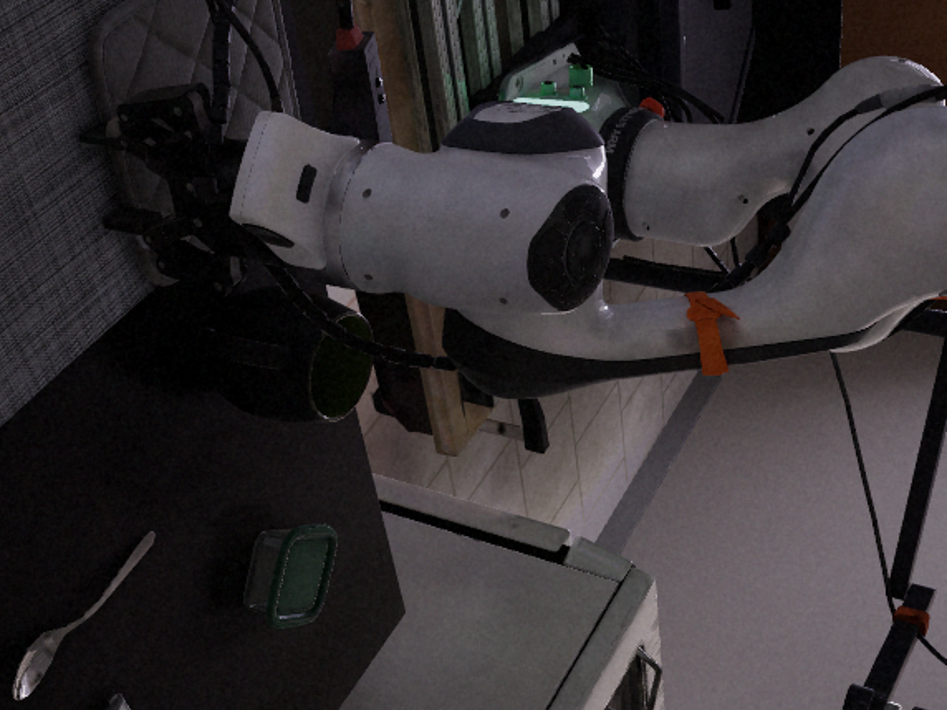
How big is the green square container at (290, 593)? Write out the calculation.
Real span ≈ 9.1 cm
Edge pixels: (277, 628), (300, 526)
Span in pixels = √((300 − 277)² + (628 − 526)²) = 105 px
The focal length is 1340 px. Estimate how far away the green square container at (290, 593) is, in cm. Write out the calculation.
Distance = focal length × real span ÷ span in pixels = 1340 × 9.1 ÷ 105 = 116.1 cm
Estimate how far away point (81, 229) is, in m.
0.91
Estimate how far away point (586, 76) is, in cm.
130.7
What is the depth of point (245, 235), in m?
0.80
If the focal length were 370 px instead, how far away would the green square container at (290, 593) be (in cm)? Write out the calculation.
Distance = focal length × real span ÷ span in pixels = 370 × 9.1 ÷ 105 = 32.1 cm
